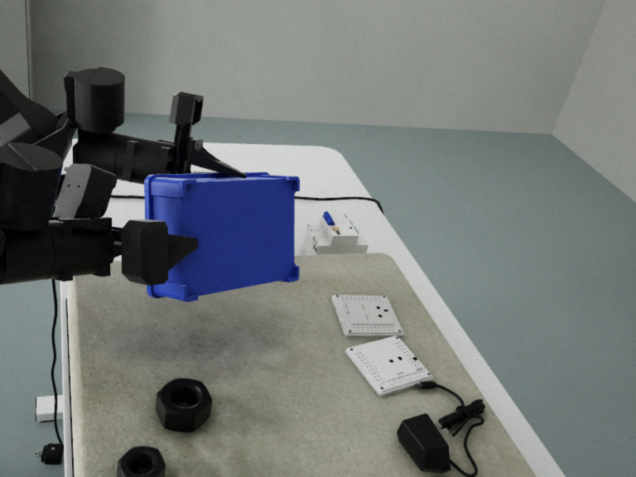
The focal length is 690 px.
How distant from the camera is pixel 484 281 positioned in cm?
247.6

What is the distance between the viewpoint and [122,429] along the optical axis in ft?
2.41

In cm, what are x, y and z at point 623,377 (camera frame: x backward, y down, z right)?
(-217.0, 43.8, 96.3)

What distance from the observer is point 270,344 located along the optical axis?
889 mm

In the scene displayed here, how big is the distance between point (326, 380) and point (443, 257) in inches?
69.78

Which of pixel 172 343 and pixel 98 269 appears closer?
pixel 98 269

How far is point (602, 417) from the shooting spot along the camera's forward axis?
2.00 metres

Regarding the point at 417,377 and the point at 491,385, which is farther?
the point at 491,385

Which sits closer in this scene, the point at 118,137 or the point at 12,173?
the point at 12,173

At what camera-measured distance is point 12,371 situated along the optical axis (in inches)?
67.92

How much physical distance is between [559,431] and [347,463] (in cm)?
135.8

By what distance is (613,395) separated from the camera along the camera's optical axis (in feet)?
6.85

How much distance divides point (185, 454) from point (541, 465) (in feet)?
1.51

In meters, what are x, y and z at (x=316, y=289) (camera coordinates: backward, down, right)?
(-1.007, 0.075, -0.002)

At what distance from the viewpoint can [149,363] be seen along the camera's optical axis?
82.3 centimetres

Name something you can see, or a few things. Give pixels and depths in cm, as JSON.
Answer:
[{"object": "white socket panel", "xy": [378, 363], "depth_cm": 88.6}, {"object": "black power adapter", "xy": [416, 445], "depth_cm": 76.1}]

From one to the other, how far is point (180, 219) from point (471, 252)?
79.12 inches

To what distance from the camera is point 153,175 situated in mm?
787
